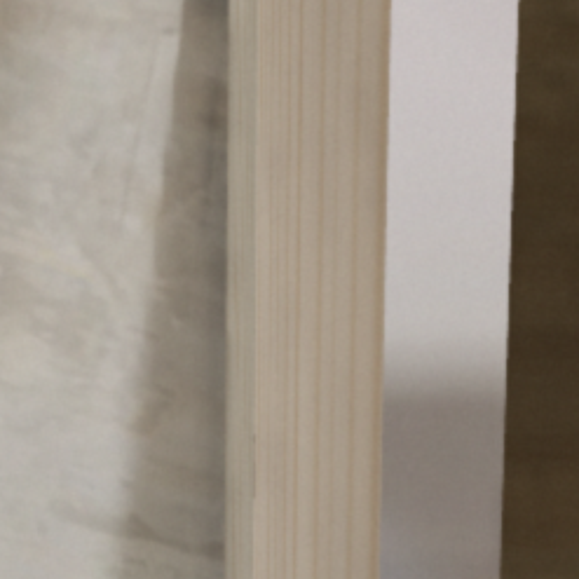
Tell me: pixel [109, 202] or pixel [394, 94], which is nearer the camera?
pixel [394, 94]
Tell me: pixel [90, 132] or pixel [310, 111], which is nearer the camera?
pixel [310, 111]
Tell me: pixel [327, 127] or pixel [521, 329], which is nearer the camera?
pixel [327, 127]
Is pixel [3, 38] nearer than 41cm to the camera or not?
yes
